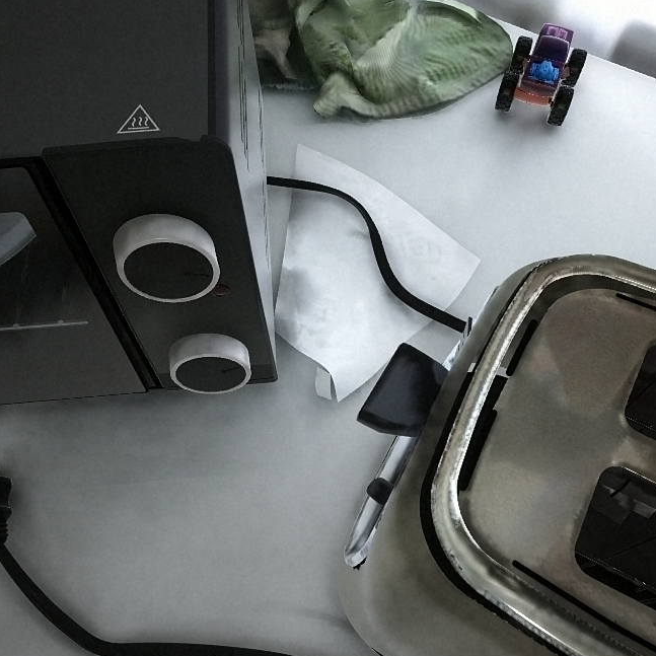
In this picture, how far from the camera is the spot at pixel <307, 367>, in cm? Format: JSON
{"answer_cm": 42.4}

At what distance from the camera does the toy car at <556, 54> appear, in cm? Format: JSON
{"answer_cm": 47.4}

Need the camera-distance difference: the white tissue at <315, 287> minus the spot at pixel <548, 527>. Report lengths in cm. Format: JSON
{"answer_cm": 23.7}

Determine the additional camera distance of the spot at pixel <260, 56> over the spot at pixel <201, 426>. Report lengths in cm. Format: JSON
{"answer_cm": 11.6}

